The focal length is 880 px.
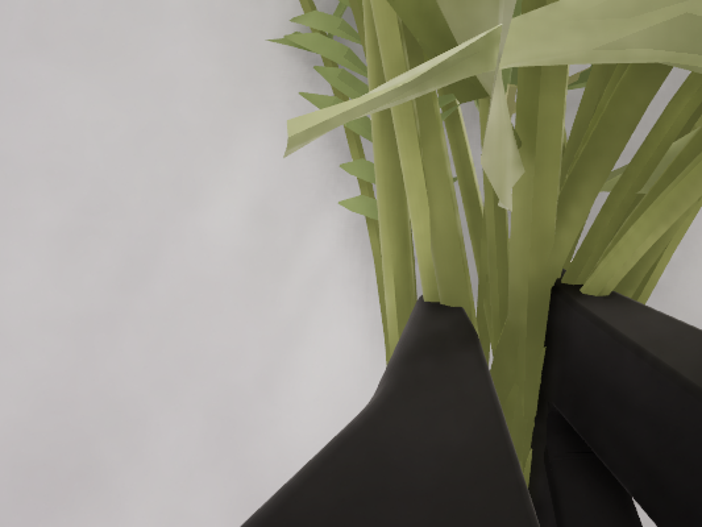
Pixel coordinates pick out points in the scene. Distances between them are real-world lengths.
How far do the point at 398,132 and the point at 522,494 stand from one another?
0.038 meters

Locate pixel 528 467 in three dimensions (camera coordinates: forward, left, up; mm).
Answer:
(82, -16, -19)

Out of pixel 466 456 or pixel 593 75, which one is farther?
pixel 593 75

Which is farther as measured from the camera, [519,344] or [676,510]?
[519,344]

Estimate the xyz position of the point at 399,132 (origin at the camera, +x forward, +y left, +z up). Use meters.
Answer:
(0.071, -0.004, 0.011)

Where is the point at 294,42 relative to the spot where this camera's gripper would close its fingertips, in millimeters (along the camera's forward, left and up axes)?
(10, 20, 32)

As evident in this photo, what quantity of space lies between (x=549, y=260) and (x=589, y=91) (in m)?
0.014

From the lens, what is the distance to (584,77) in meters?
0.080

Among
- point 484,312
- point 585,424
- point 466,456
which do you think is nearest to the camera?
point 466,456

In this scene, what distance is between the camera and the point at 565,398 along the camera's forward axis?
0.068m

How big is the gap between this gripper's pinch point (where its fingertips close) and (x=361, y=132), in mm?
25

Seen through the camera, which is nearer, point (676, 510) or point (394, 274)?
point (676, 510)

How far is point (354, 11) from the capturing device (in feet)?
0.305

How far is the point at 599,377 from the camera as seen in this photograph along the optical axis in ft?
0.197

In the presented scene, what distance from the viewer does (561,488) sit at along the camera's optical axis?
0.241 ft

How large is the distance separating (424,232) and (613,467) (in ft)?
0.086

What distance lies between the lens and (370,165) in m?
0.095

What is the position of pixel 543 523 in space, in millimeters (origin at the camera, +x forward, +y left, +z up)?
(76, -17, -23)

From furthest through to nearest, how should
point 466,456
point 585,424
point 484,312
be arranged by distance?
point 484,312, point 585,424, point 466,456

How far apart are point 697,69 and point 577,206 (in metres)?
0.015

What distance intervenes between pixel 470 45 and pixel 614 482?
0.047 m

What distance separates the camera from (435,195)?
0.073m

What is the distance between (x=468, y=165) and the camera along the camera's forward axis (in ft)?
0.291

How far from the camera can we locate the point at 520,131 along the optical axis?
0.218 ft
